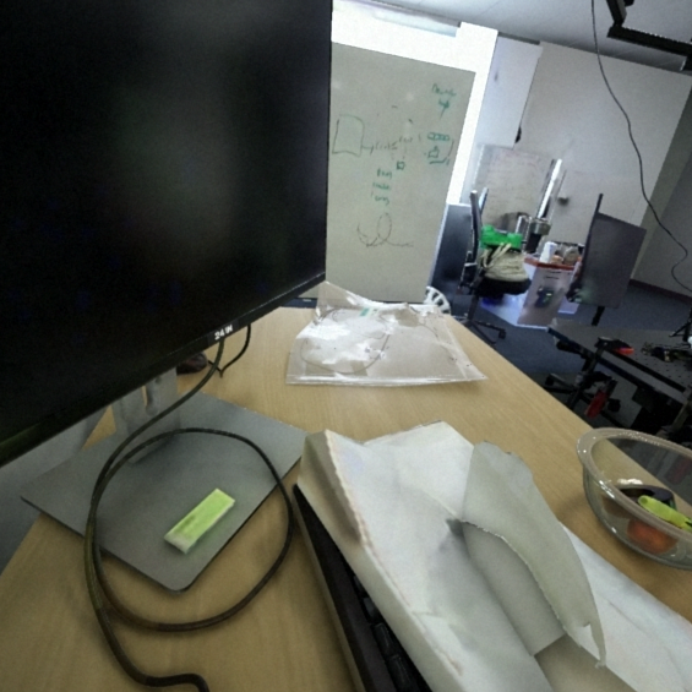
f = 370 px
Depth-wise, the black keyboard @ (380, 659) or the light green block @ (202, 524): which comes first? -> The black keyboard.
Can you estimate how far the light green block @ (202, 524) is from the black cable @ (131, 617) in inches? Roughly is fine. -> 3 in.
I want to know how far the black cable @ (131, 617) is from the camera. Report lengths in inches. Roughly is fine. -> 10 in.
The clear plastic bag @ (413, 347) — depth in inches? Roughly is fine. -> 30 in.
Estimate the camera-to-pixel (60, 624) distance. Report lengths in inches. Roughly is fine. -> 10 in.
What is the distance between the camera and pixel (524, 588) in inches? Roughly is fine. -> 11 in.
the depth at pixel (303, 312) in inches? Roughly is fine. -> 37 in.
